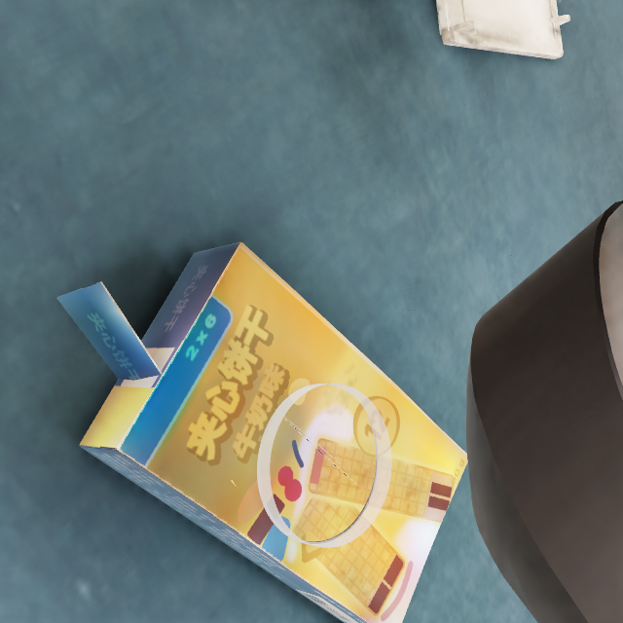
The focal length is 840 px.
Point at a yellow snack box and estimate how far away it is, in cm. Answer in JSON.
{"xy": [201, 439], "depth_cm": 28.5}
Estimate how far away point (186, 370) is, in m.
0.283
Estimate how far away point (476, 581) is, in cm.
41.4
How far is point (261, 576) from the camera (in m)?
0.333
